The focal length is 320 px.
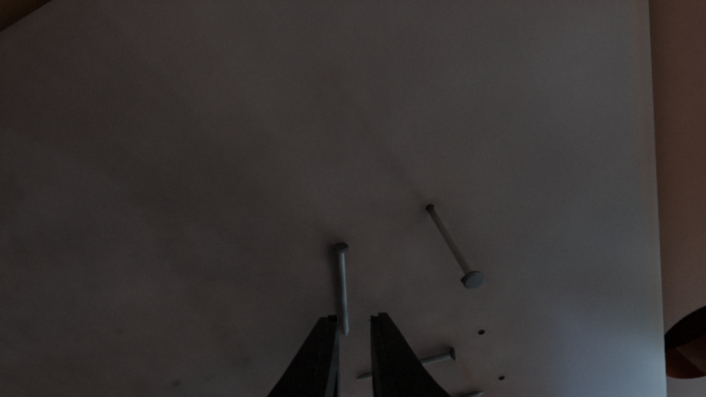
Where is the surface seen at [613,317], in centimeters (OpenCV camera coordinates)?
(9.5, 4.3, 11.7)

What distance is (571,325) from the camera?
118mm

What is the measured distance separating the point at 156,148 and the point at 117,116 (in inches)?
0.44

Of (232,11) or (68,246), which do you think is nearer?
(232,11)

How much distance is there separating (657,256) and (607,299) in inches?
0.82

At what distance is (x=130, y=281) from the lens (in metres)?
0.10

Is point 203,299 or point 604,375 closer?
point 203,299

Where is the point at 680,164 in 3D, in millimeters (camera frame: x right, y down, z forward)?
(109, -11, 107)

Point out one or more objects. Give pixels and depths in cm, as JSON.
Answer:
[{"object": "metal nail", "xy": [470, 277], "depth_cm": 6.8}]

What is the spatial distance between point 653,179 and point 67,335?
191 mm

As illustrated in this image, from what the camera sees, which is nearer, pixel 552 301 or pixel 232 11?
pixel 232 11

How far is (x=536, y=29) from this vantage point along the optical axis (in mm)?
76

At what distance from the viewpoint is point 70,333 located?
0.352ft

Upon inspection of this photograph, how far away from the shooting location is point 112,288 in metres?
0.10

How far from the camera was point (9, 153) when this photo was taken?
82 millimetres

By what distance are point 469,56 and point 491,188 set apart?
0.04 m

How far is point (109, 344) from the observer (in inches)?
4.34

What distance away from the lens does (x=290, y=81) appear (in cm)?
7.8
